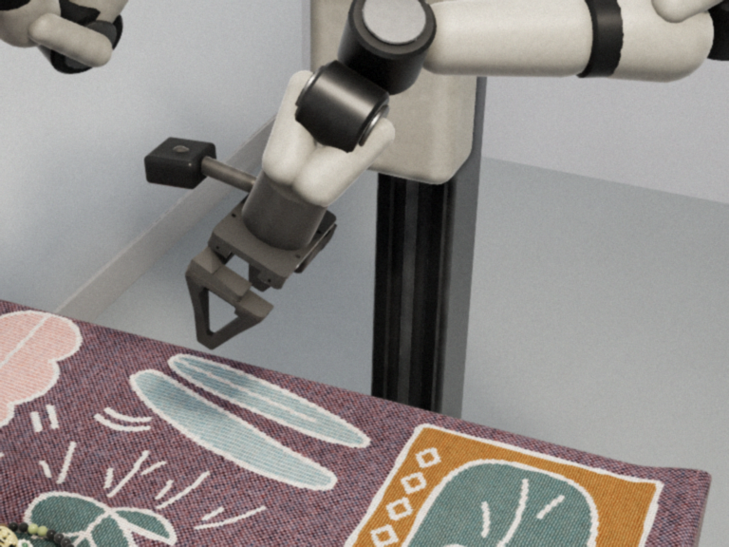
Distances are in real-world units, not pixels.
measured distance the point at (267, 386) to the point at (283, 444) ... 0.081m
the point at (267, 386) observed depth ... 1.117m
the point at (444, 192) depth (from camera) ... 1.517m
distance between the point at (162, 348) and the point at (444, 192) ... 0.478m
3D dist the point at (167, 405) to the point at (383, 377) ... 0.628m
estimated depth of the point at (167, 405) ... 1.091m
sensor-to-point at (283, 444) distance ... 1.050m
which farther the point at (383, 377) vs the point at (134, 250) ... the point at (134, 250)
